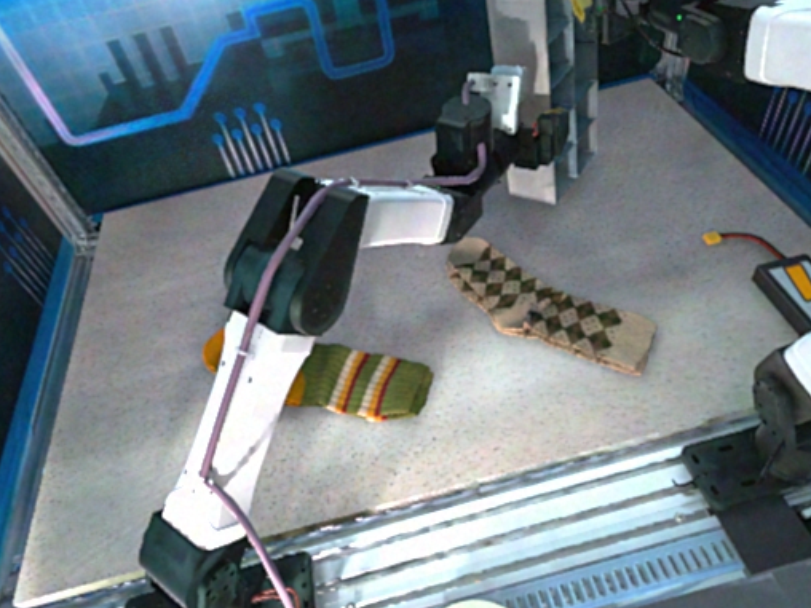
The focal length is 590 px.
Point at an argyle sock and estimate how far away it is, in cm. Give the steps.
Position in the image: (573, 327)
Edge pixels: (450, 264), (643, 356)
Apparent size = √((643 - 450)² + (356 - 264)²) = 214 px
Physical size ≈ 29.1 cm
Depth = focal length · physical size / apparent size = 590 · 29.1 / 214 = 80.2 cm
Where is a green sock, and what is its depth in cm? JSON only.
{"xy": [377, 396], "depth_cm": 75.1}
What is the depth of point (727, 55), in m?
0.482
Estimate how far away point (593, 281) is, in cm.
83.8
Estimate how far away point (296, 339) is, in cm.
49.2
